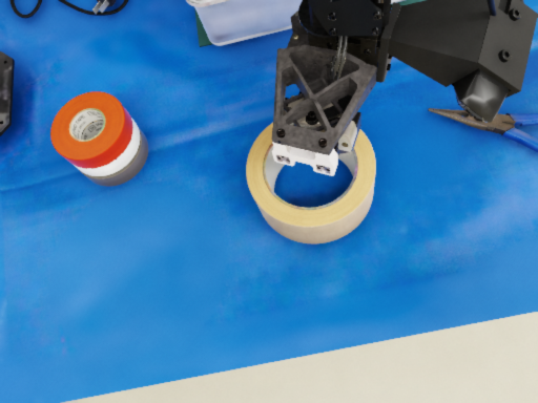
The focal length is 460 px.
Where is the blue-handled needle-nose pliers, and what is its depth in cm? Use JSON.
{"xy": [503, 123], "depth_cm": 42.5}
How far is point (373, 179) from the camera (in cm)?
38.0
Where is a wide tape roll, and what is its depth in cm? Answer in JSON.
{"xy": [340, 214], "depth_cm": 37.4}
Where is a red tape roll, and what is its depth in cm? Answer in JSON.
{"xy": [94, 154], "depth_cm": 42.2}
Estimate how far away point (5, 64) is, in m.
0.506
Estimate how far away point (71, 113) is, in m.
0.443
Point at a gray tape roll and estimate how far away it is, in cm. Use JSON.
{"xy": [126, 172], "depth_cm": 45.9}
